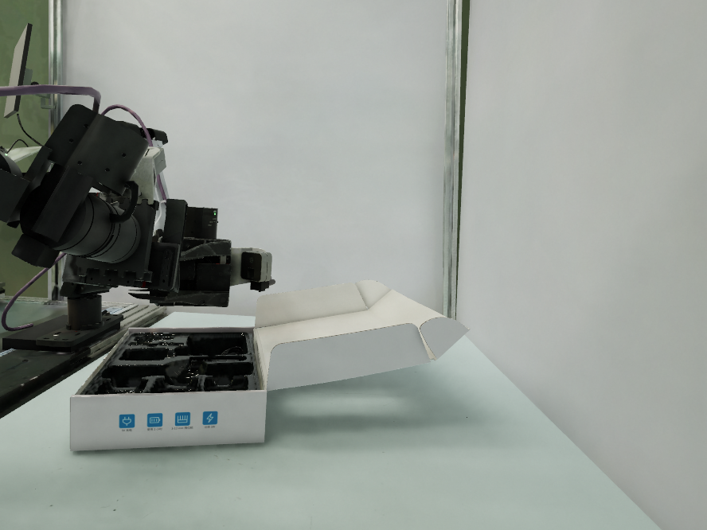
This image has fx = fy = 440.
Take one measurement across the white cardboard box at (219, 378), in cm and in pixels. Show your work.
True span ~ 45.0 cm
Opposite edges: (70, 415), (457, 321)
Apparent span = sqrt((457 - 70)**2 + (415 - 321)**2) = 398 px
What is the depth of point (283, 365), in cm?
50.5
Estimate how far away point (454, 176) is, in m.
1.066
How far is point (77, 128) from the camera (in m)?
0.367
